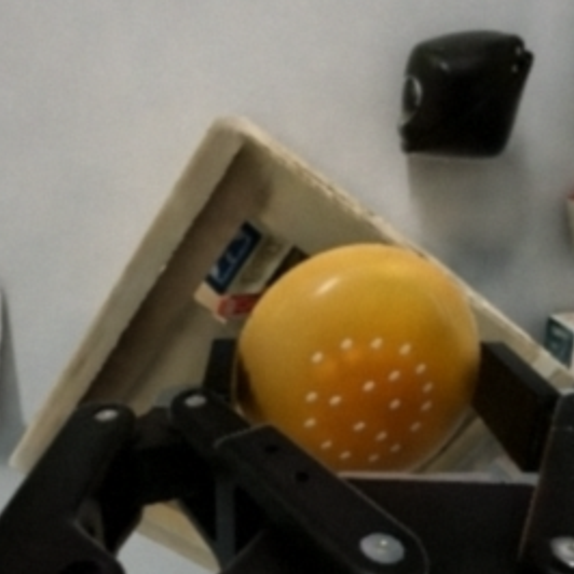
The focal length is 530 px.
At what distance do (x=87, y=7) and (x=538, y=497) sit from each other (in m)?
0.28

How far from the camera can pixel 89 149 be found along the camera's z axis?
0.29 meters

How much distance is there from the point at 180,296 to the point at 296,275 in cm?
4.8

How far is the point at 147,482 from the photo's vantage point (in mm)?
109

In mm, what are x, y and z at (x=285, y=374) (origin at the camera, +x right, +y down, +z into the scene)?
(-1, 25, 144)

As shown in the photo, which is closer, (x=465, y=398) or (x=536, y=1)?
(x=465, y=398)

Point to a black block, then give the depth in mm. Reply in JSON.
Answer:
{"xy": [486, 78], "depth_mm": 236}

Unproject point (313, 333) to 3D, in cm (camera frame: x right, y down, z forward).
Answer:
(0.7, 1.3, 14.2)

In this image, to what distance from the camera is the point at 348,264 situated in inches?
5.69

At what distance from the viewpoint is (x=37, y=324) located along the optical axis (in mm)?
314

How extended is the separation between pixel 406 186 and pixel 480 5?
89mm

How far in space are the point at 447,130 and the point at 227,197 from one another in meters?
0.12

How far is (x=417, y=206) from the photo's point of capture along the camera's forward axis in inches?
11.91

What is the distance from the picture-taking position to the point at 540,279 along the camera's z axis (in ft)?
1.04

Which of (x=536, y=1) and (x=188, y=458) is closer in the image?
(x=188, y=458)

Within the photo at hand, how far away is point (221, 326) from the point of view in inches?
7.08

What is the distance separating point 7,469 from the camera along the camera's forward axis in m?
0.34
